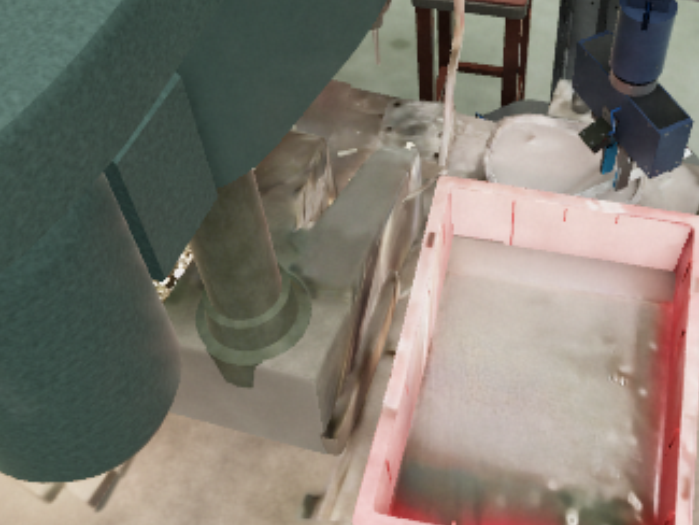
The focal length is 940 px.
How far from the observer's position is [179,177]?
63.0 centimetres

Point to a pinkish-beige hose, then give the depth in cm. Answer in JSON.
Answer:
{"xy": [459, 41], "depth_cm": 91.9}

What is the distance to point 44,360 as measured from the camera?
52.7 centimetres

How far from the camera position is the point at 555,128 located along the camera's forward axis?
3.940ft

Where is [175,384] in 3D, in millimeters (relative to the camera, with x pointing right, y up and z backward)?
(-115, -80, -658)

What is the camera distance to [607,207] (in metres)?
1.027

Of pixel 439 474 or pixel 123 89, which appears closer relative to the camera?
pixel 123 89

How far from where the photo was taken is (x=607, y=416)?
3.232ft

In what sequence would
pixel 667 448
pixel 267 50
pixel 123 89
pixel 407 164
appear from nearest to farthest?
pixel 123 89, pixel 267 50, pixel 667 448, pixel 407 164

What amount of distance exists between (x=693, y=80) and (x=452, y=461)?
5.995 ft

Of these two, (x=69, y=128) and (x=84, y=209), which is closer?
(x=69, y=128)

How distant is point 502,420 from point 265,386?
0.813ft

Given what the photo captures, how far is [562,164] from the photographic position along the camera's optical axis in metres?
1.166

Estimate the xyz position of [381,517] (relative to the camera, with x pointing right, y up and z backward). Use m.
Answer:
(0.032, -0.228, -0.878)

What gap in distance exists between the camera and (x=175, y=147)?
24.11 inches

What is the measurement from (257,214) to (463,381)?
0.337 metres

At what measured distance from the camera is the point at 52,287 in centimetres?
49.5

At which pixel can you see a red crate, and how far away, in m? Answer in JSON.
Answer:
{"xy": [594, 483], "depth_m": 0.947}

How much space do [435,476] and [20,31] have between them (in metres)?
0.657
